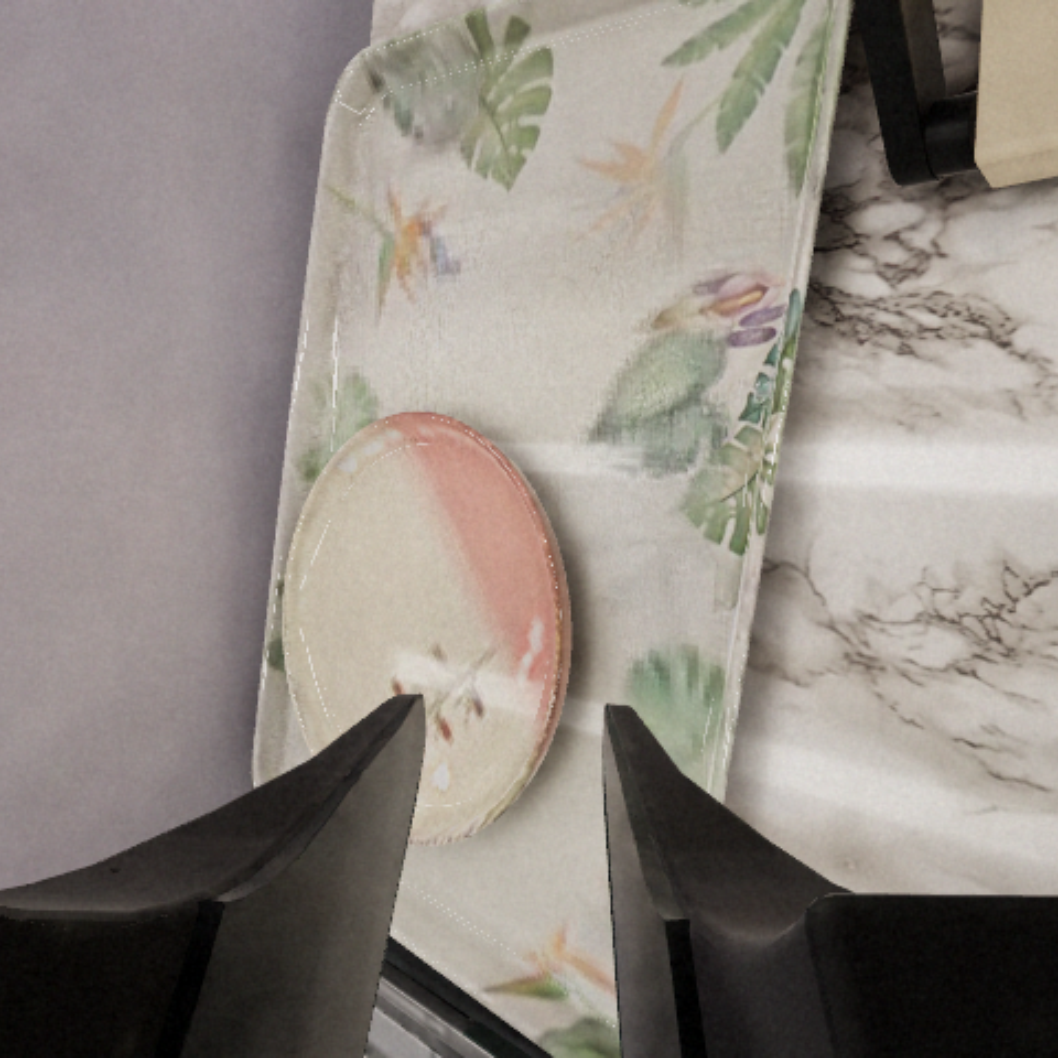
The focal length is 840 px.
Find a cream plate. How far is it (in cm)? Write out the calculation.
Position in the image: (433, 569)
Edge pixels: (426, 412), (426, 845)
Size in the image = 845 − 412 = 433 px
Physical size ≈ 20.8 cm
Distance from the camera = focal length × physical size ÷ size in the image = 840 × 20.8 ÷ 433 = 40.4 cm
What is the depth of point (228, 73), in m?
0.465
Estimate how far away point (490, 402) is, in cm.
40.4
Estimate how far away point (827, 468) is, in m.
0.301
